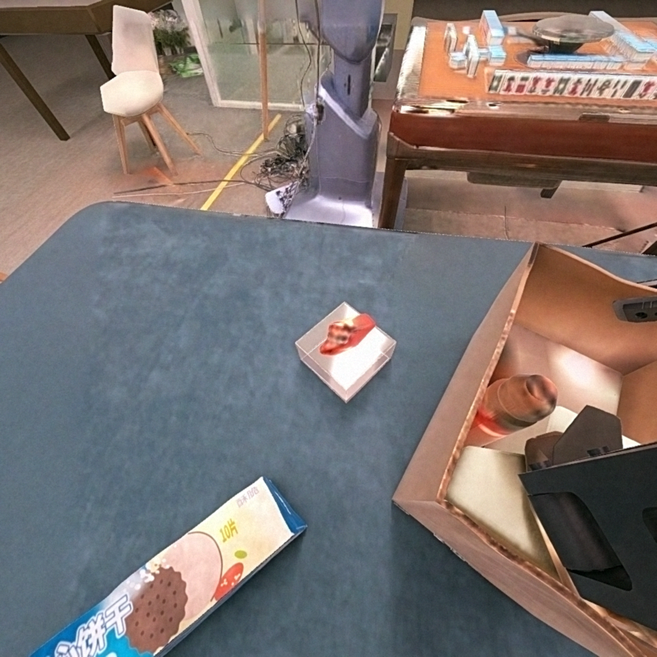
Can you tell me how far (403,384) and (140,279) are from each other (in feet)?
1.397

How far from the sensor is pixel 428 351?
13.86 inches

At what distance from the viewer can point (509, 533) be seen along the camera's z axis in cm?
15.8

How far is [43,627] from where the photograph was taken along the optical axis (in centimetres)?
23.0

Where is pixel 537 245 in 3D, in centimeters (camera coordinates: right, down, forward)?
(17.1, -6.8, 22.7)

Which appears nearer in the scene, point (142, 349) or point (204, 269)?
point (142, 349)

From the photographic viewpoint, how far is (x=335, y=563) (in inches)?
9.62

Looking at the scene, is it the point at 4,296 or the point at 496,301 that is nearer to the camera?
the point at 496,301

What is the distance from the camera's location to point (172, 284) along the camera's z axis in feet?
1.412

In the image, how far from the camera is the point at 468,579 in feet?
0.773

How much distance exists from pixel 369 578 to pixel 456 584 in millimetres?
73

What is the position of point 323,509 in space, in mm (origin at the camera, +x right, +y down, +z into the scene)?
(-5, 173, 266)

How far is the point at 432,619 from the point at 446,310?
1.036 ft

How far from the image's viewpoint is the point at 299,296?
16.05 inches

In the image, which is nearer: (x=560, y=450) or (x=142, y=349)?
(x=560, y=450)

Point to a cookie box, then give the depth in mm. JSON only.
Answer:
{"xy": [231, 561], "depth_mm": 211}

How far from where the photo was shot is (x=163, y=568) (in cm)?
21.2

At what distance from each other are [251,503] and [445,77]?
120.0cm
